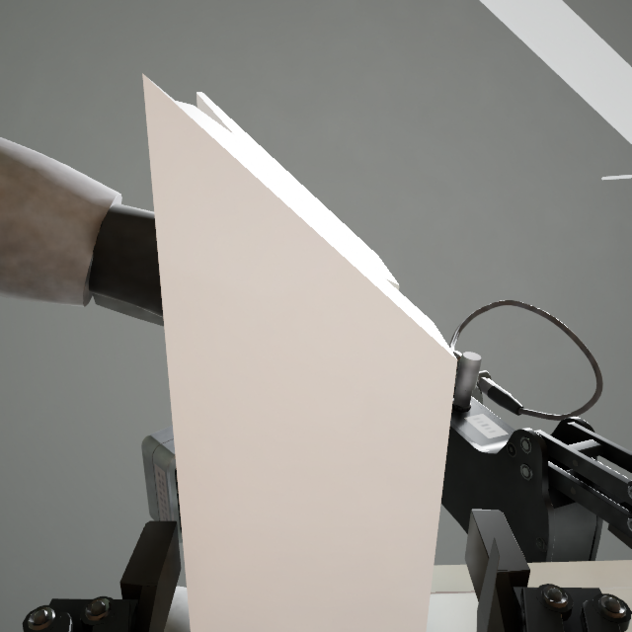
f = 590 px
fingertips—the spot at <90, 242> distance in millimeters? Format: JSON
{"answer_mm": 248}
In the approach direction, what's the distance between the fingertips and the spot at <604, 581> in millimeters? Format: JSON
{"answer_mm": 27}
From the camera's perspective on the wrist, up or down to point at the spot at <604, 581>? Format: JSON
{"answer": "down"}
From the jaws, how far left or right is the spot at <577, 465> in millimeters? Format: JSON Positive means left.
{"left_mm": -84}
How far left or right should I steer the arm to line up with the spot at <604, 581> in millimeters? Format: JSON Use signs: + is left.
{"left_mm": -88}
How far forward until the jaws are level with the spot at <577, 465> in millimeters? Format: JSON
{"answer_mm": 49}
